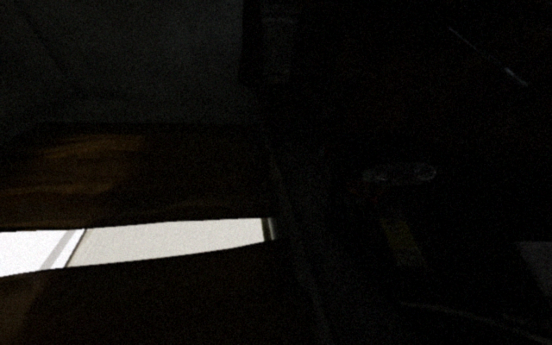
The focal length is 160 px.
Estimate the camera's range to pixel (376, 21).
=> 0.944 m.
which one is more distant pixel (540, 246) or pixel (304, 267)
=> Pixel (304, 267).
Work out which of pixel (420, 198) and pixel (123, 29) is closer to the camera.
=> Pixel (420, 198).
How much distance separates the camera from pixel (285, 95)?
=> 1.479 m.
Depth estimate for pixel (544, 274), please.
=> 0.277 m.
